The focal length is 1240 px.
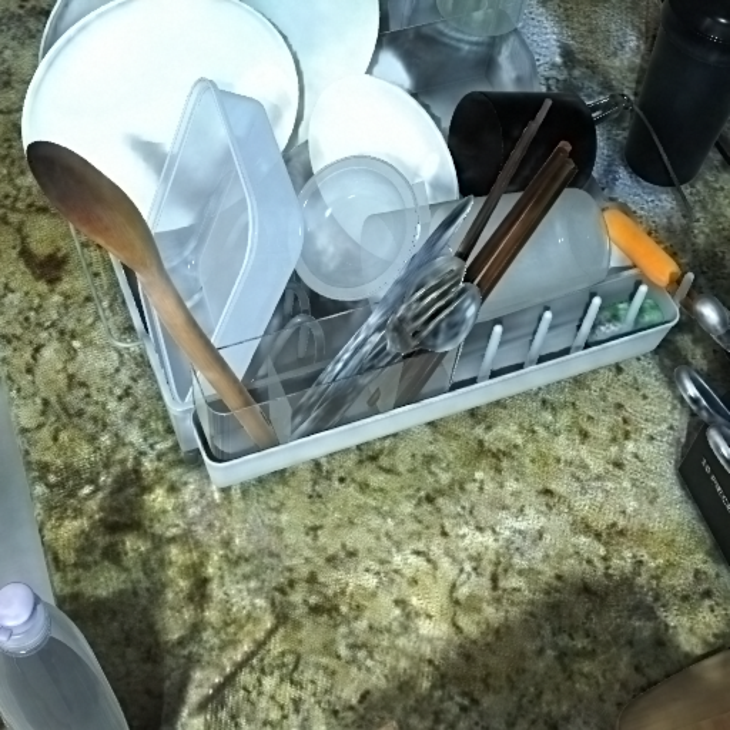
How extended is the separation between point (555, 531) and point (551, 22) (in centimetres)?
54.5

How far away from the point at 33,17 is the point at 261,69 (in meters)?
0.225

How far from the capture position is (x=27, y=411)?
0.945 m

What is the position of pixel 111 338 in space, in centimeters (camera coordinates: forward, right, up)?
(88.4, -18.1, 1.9)

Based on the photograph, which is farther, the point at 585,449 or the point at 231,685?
the point at 585,449

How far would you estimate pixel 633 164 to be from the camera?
1108 millimetres

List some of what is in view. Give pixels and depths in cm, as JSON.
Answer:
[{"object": "chopstick", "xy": [535, 206], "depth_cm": 76.0}, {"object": "small clear bowl", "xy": [337, 258], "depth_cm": 82.7}, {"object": "wooden spoon", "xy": [91, 187], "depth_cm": 62.9}]

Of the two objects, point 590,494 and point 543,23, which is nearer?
point 590,494

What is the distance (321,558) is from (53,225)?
372mm

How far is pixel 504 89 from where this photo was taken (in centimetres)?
111.2

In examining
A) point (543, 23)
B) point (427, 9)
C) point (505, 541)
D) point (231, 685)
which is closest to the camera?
point (231, 685)

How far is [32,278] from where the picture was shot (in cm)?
100.9

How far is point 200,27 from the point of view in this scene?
2.908 feet

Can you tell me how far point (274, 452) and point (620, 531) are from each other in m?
0.276

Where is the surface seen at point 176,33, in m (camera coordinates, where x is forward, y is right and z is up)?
(0.883, -0.135, 0.237)

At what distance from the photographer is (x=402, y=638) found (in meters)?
0.874

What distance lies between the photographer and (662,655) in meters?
0.882

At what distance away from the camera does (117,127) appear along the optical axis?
3.010 ft
